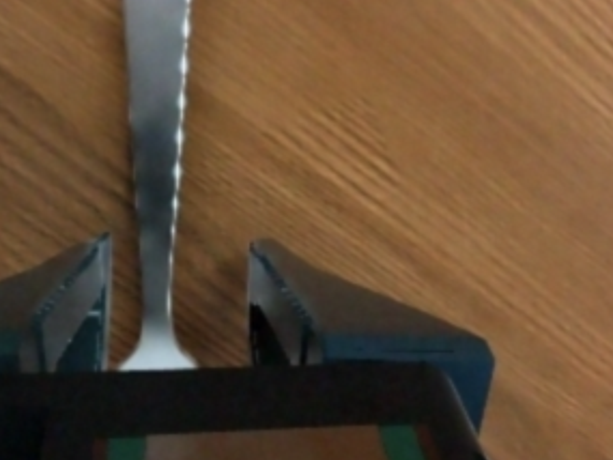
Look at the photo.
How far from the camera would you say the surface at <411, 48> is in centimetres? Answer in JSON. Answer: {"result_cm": 17.7}
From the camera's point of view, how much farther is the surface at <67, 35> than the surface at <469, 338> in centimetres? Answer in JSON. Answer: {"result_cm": 5.9}
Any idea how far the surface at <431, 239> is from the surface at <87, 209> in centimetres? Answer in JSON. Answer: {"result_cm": 8.3}
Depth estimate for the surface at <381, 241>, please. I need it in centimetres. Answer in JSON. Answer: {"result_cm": 20.0}
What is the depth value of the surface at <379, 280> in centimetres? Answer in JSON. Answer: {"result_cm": 20.5}
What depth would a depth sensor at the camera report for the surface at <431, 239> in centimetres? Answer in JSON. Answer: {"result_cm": 20.2}
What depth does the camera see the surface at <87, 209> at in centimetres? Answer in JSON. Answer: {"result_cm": 18.2}
